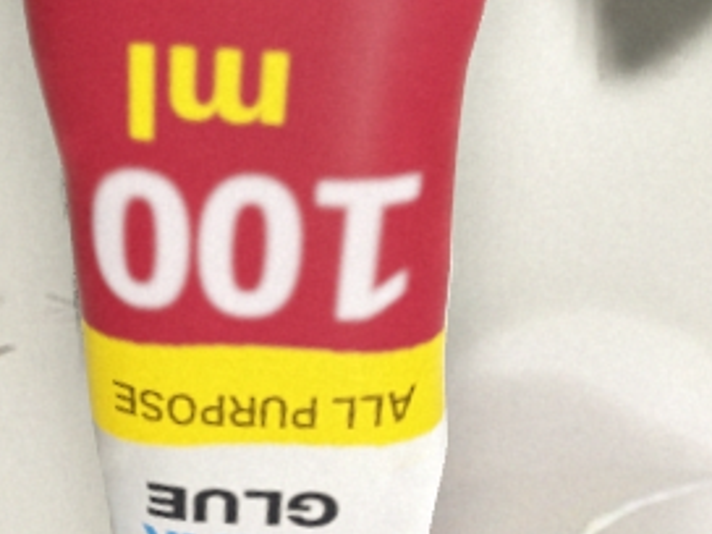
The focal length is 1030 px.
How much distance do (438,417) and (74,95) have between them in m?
0.06

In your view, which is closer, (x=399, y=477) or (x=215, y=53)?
(x=215, y=53)

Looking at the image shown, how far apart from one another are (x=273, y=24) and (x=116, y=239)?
31 millimetres

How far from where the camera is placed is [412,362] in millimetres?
123

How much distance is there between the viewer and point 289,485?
0.13 m

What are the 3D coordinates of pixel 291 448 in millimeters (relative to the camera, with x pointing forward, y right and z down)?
(126, -8, 21)

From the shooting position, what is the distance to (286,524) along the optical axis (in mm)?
131

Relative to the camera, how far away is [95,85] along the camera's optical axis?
104 mm

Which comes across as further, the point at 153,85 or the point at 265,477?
the point at 265,477

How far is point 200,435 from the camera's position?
124mm

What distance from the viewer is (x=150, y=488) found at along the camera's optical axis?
0.423 feet

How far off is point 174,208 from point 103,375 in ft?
0.09

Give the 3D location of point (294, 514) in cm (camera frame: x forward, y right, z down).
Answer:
(13.0, -0.8, 3.0)

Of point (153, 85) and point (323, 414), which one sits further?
point (323, 414)

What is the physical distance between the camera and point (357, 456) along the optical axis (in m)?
0.13

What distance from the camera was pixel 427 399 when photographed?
12.7 cm

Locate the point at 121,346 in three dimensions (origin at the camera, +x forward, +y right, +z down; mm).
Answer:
(120, -27, 9)

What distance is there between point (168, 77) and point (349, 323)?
1.36 inches

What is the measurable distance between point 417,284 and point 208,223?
25 mm

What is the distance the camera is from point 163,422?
0.12 meters
